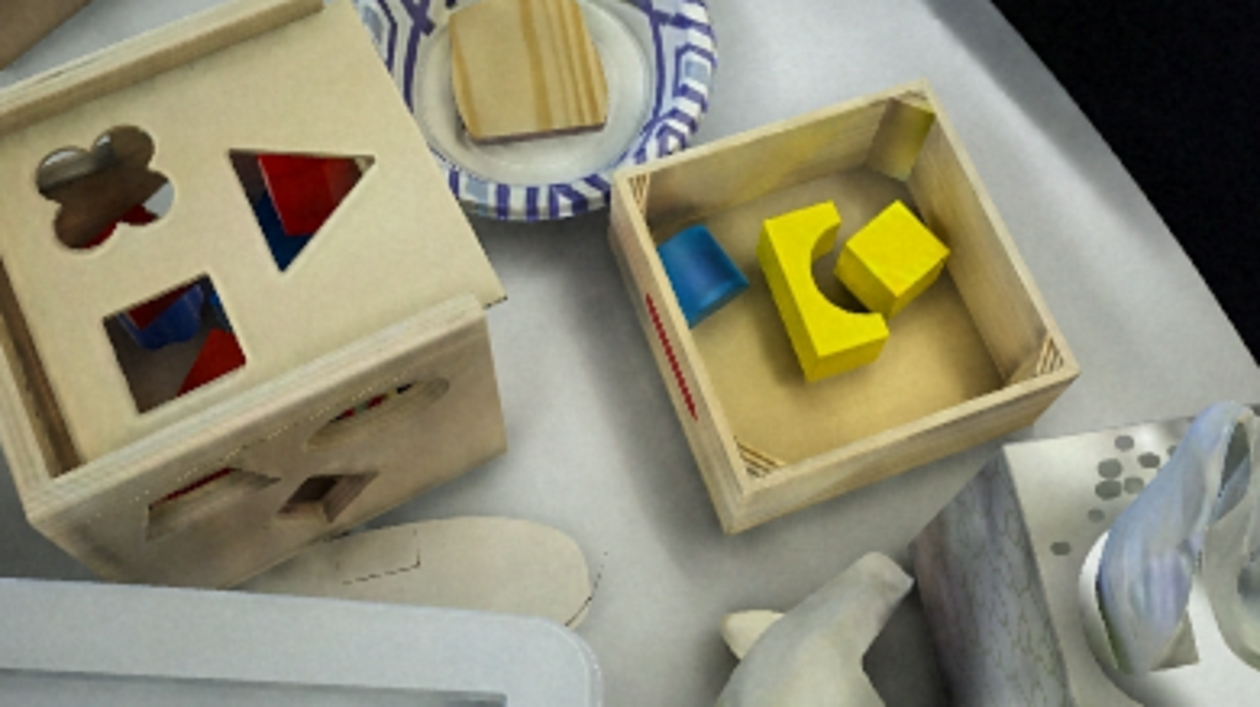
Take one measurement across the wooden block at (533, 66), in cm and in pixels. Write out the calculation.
True size ≈ 6.3 cm
Edge pixels: (452, 75), (600, 59)
Size in the image = √((600 - 452)² + (75 - 59)²) = 149 px
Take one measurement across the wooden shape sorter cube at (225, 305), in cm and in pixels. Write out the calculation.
True size ≈ 18.9 cm
Edge pixels: (122, 41), (319, 542)
Size in the image = √((319 - 122)² + (542 - 41)²) = 538 px
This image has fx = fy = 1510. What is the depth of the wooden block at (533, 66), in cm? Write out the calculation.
Depth = focal length × true size / size in the image = 1510 × 6.3 / 149 = 63.8 cm
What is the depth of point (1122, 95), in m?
1.548
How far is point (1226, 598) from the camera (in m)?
0.409
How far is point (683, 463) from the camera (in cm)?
58.1
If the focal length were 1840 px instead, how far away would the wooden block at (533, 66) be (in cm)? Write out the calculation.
Depth = focal length × true size / size in the image = 1840 × 6.3 / 149 = 77.8 cm
